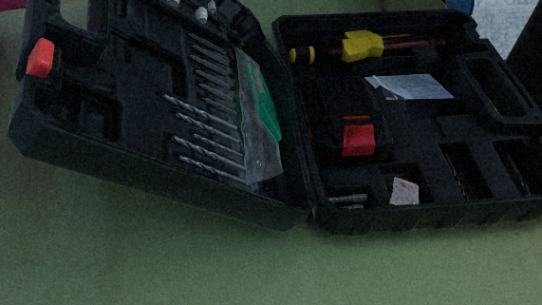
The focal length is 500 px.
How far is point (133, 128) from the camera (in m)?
0.375
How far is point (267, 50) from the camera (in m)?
0.554
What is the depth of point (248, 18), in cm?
58.1
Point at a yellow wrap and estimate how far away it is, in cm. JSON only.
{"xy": [363, 42], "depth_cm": 57.5}
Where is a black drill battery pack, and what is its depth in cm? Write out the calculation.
Pixel: (329, 105)
Edge pixels: (308, 129), (381, 111)
Apparent span = √((381 − 308)² + (129 − 111)²) = 75 px
Physical span ≈ 7.2 cm
Depth = focal length × physical span / apparent span = 500 × 7.2 / 75 = 48.0 cm
